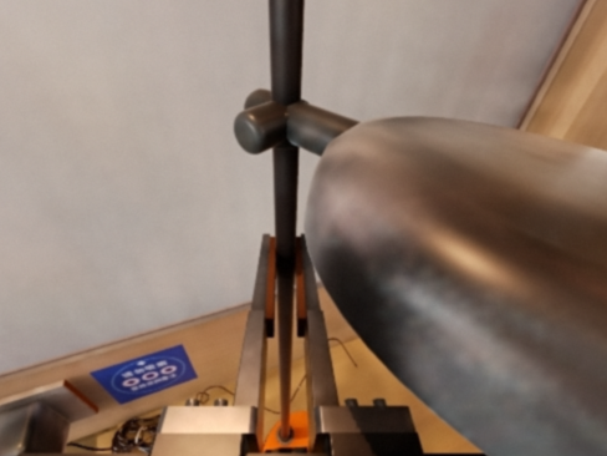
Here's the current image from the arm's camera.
> Find the distance between the desk lamp seen at (570, 371) and the camera. Answer in meters. Answer in JSON.
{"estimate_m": 0.028}
> Give the depth of the coiled cable seen at (131, 447) relative to the camera. Answer in meters. Answer in JSON.
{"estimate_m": 0.373}
> How far is the desk lamp seen at (570, 371) to the coiled cable seen at (131, 447)? Answer in meters. Answer in JSON.
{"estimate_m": 0.499}
> Let me know the depth of the point at (302, 249). Answer in meters. Answer in JSON.
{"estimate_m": 0.140}
> I'd like the distance from the camera to the point at (217, 451). Answer in meters. Answer in JSON.
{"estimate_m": 0.073}
> What's the depth of the point at (394, 125) in this frame? Answer in meters. Answer in JSON.
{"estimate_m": 0.068}
> Give the 3D distance separating the point at (217, 451) and the point at (394, 125). Answer in meters. Answer in JSON.
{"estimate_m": 0.090}
